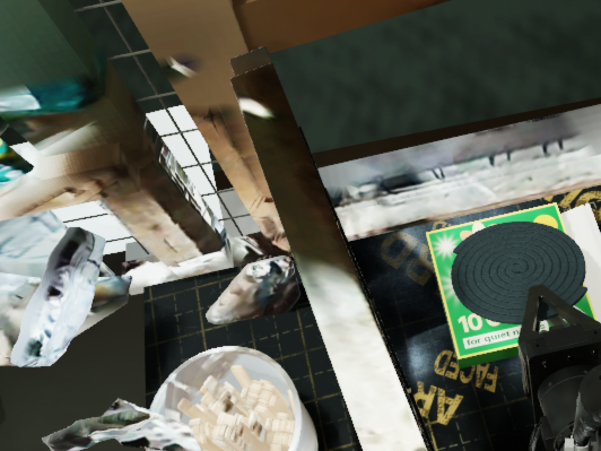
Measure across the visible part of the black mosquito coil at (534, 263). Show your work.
Physical size ≈ 12.5 cm
Opposite edges: (454, 292), (580, 248)
Size in the image = √((580 − 454)² + (292 − 248)²) = 133 px
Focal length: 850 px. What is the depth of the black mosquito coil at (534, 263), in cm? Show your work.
Depth = focal length × physical size / size in the image = 850 × 12.5 / 133 = 79.9 cm
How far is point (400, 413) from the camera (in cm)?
44.4
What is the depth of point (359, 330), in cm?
46.9
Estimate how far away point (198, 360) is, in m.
0.732
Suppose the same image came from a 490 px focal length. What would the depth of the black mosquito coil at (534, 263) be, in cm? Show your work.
Depth = focal length × physical size / size in the image = 490 × 12.5 / 133 = 46.1 cm
